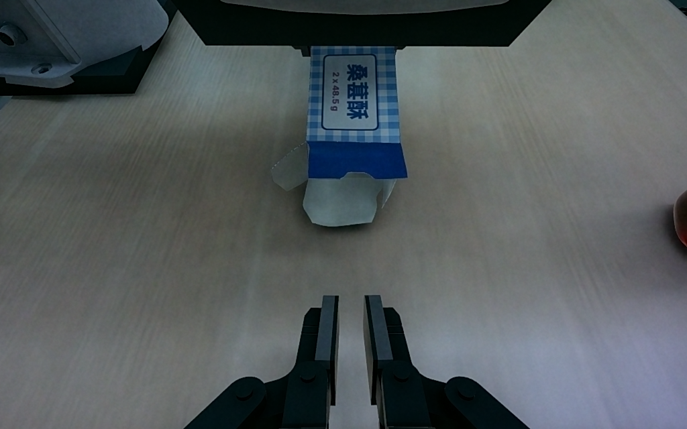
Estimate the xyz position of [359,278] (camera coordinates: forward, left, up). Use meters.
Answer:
(0.213, -0.010, -0.040)

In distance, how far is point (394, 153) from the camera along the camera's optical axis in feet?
0.613

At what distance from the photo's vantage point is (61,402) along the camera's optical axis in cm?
17.5

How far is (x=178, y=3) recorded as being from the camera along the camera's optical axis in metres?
0.083

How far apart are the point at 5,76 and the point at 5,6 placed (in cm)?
5.8

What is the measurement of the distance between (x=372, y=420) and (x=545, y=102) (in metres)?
0.297

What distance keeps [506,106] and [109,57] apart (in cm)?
36.1

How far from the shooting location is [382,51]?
0.706ft

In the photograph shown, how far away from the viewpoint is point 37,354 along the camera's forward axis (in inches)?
7.39

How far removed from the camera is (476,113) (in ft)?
0.989

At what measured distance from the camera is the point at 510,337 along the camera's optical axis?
192 millimetres

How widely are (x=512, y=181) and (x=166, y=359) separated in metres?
0.254

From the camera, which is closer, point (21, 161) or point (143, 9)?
point (21, 161)

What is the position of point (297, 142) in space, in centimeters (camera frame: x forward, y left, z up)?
(28.1, 3.7, 5.9)

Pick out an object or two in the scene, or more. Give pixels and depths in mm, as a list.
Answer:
- long open blue box (349, 148): 190 mm

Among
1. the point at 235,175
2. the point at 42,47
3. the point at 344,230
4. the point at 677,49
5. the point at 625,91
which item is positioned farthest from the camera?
the point at 677,49

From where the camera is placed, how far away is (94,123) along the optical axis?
296mm

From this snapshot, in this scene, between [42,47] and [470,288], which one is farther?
[42,47]
